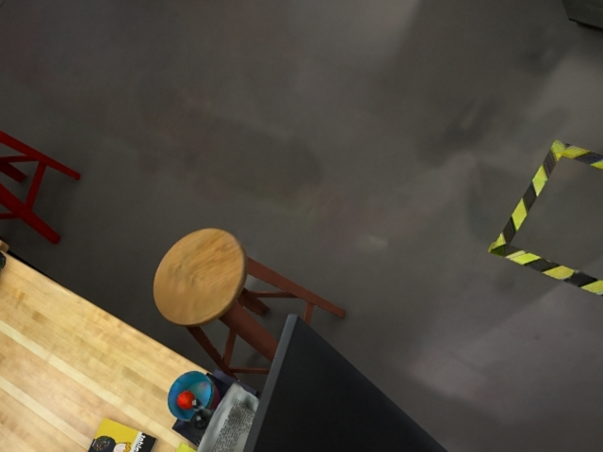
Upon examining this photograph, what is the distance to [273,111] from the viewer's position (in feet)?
14.672

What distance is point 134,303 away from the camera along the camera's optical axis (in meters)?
4.325

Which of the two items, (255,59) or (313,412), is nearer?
(313,412)

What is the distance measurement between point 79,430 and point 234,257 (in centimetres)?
74.9

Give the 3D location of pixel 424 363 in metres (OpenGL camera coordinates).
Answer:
(0.416, -0.464, -3.637)

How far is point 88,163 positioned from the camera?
189.95 inches

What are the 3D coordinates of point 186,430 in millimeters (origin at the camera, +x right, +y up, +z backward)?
(-283, -502, -2628)

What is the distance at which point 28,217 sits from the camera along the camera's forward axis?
178.77 inches

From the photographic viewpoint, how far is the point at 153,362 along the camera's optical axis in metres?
2.846

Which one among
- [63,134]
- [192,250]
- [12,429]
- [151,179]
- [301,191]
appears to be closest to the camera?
[12,429]

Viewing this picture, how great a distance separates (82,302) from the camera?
10.051 ft

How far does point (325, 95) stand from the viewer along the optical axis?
4387 millimetres

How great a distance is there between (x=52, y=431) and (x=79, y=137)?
2.276 m

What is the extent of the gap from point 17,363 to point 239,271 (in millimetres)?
707

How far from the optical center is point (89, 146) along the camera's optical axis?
487.1cm

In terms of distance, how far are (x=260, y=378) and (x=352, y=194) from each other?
0.782 meters

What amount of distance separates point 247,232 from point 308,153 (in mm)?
401

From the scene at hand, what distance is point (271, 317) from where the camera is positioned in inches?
157.38

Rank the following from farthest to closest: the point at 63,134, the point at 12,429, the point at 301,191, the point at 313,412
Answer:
the point at 63,134
the point at 301,191
the point at 12,429
the point at 313,412

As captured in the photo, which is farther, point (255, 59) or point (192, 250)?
point (255, 59)

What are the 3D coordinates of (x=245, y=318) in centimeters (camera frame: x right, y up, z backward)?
(-17.6, -29.1, -337.0)

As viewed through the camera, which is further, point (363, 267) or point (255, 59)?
point (255, 59)

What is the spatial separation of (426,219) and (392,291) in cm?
29.6
